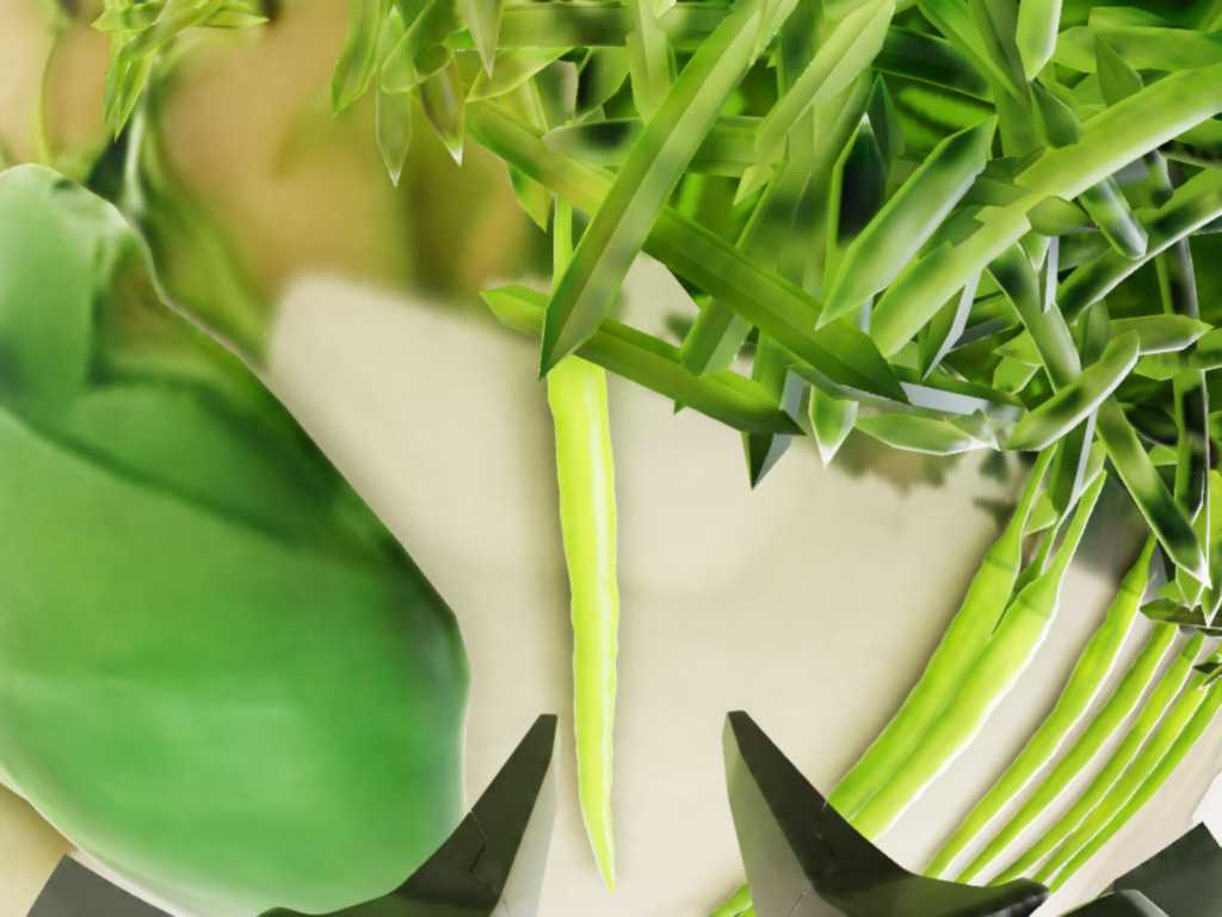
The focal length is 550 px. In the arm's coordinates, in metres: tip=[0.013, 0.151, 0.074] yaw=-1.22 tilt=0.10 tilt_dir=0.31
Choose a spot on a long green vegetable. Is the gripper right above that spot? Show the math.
Long green vegetable: at (587, 449)
Going straight down, the gripper lands at: (632, 603)
Error right in the image: about -0.013 m
Error up in the image: about 0.055 m
Image right, in the arm's axes = (cos(yaw), sin(yaw)) = (cos(-1.22), sin(-1.22)) = (0.344, -0.939)
Image up, in the arm's axes = (-sin(yaw), cos(yaw)) = (0.939, 0.344)
Move = error right * image right + error up * image up = -0.013 * (0.344, -0.939) + 0.055 * (0.939, 0.344) = (0.047, 0.031) m
Target = tip + move = (0.013, 0.151) + (0.047, 0.031) = (0.060, 0.182) m
Length of the move = sqrt(0.047^2 + 0.031^2) = 0.056 m
Lined up (within 0.02 m)? 0.056 >= 0.02, so no
